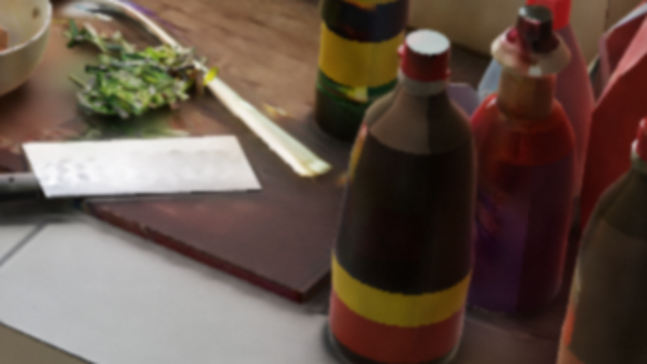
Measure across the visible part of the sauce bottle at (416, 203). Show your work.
True size ~ 9.5 cm
Endpoints: (343, 198), (474, 208)
Size in pixels = sqrt((474 - 343)**2 + (208 - 198)**2) = 131 px
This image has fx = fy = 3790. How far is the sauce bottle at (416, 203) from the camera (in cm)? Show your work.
Depth = focal length * true size / size in pixels = 3790 * 9.5 / 131 = 274.8 cm
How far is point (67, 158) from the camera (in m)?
2.991
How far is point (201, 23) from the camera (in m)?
3.162
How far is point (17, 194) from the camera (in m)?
2.947
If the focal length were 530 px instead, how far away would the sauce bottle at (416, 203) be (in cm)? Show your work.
Depth = focal length * true size / size in pixels = 530 * 9.5 / 131 = 38.4 cm
